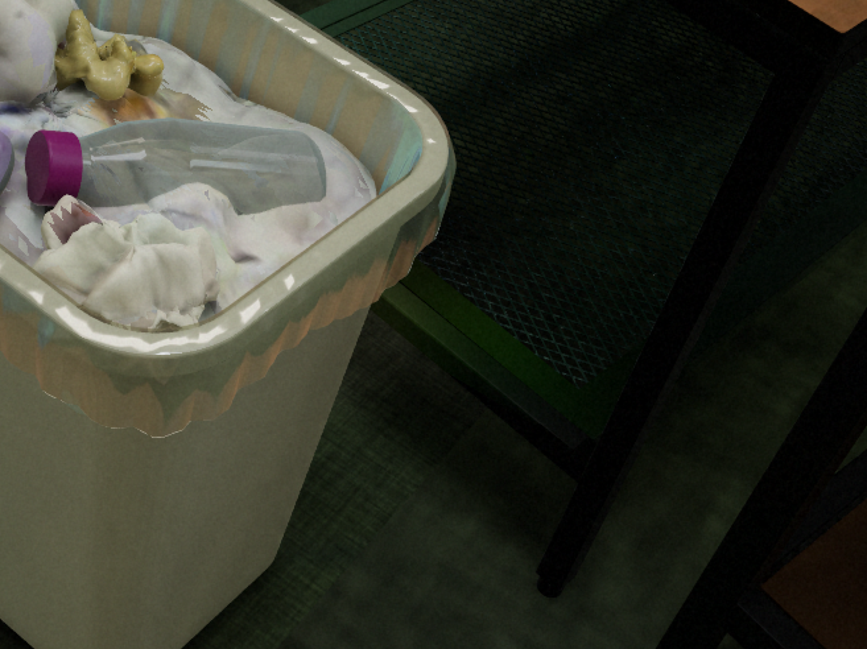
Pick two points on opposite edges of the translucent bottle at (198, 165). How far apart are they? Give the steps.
Real size ≈ 14.5 cm
Edge pixels: (25, 157), (325, 171)
Size in the image = √((325 - 25)² + (171 - 157)²) = 300 px
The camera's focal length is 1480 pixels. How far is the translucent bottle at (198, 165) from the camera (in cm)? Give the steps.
Distance from the camera = focal length × real size / size in the image = 1480 × 14.5 / 300 = 71.5 cm
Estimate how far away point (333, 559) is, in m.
0.970
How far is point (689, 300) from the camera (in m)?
0.788
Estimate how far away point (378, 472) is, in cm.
102.6
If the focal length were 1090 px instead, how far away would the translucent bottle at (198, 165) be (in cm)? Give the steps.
Distance from the camera = focal length × real size / size in the image = 1090 × 14.5 / 300 = 52.7 cm
